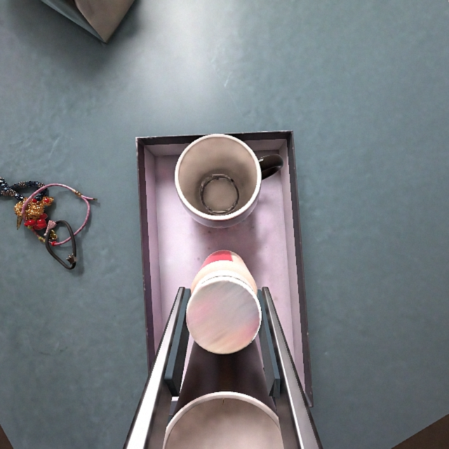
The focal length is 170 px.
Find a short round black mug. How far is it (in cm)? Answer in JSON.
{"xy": [187, 174], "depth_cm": 18.9}
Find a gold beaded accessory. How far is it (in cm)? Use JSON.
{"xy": [34, 214], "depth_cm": 20.7}
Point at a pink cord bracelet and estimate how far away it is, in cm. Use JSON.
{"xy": [23, 210], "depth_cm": 20.1}
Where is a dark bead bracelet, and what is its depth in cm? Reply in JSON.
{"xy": [22, 184], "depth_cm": 21.5}
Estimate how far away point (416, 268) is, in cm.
22.1
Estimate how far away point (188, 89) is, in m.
0.224
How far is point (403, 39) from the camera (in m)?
0.226
